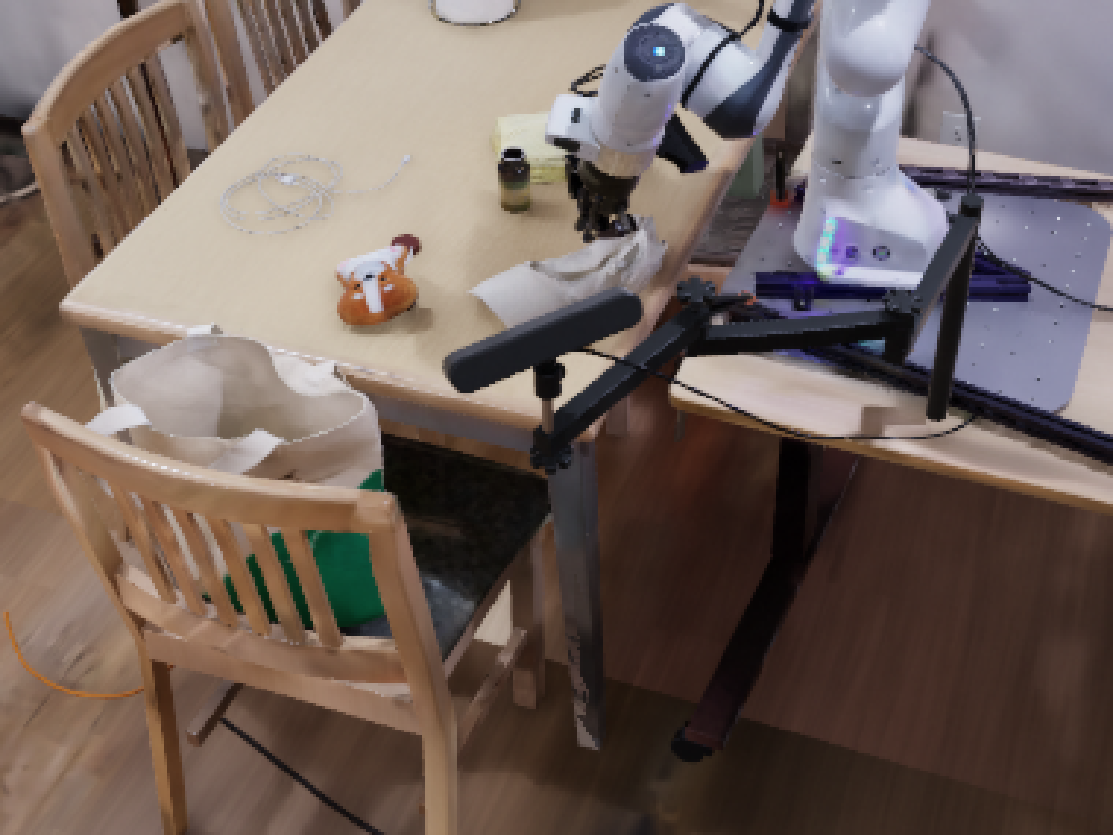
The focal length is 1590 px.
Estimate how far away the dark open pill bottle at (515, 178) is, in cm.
224.0
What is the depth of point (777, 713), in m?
2.549
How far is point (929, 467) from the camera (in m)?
1.882
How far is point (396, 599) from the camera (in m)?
1.807
